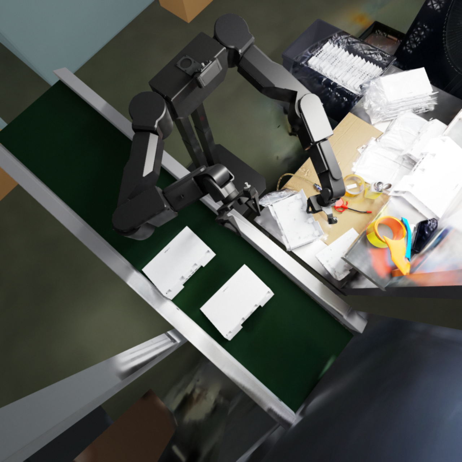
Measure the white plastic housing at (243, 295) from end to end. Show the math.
True size: about 22.7 cm
Opposite edges: (214, 325), (260, 279)
Apparent size = sqrt((260 - 214)^2 + (325 - 279)^2) = 65 px
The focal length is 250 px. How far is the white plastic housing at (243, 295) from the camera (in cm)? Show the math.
Distance from the camera = focal length * true size / apparent size = 250 * 22.7 / 65 = 87.3 cm
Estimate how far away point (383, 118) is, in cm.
127.6
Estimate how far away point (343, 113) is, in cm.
167.8
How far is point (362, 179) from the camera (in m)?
1.209
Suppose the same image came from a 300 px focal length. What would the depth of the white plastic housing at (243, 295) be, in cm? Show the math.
Distance from the camera = focal length * true size / apparent size = 300 * 22.7 / 65 = 104.8 cm
